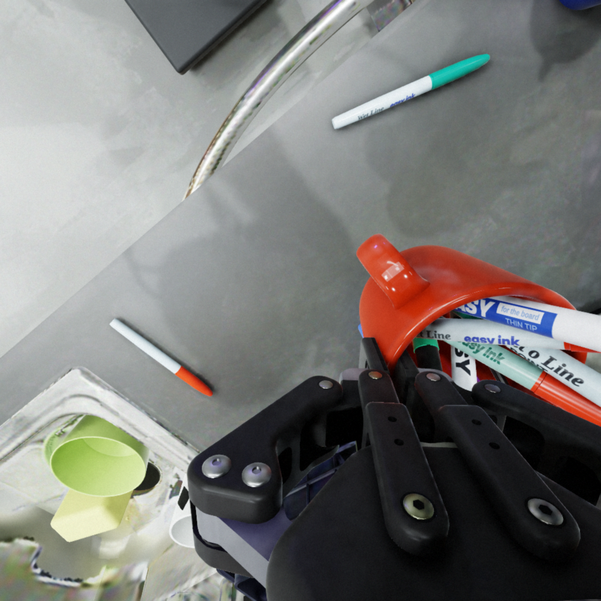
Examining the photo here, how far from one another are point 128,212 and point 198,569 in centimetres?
102.7

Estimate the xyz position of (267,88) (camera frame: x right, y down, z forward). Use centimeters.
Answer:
(-3.6, -23.6, 37.6)

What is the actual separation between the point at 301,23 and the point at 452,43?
89.6cm

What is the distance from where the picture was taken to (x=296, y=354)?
41.0 cm

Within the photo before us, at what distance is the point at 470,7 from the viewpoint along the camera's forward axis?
28.0cm

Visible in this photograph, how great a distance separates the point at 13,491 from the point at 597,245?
1.07 meters

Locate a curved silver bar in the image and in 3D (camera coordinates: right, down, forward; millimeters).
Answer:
[242,111], at (-66, -214, 382)

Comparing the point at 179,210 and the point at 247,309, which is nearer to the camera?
the point at 179,210

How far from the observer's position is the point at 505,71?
0.30 metres

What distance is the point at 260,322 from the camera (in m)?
0.39

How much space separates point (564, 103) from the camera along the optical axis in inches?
12.54

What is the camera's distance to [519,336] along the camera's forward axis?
0.14 metres

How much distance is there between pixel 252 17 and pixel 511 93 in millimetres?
942

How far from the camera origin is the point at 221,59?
38.78 inches

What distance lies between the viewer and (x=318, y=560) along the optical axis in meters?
0.06

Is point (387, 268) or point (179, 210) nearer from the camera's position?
point (387, 268)

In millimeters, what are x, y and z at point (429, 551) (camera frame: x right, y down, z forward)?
(24, 47, 63)

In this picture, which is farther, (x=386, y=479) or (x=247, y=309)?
(x=247, y=309)
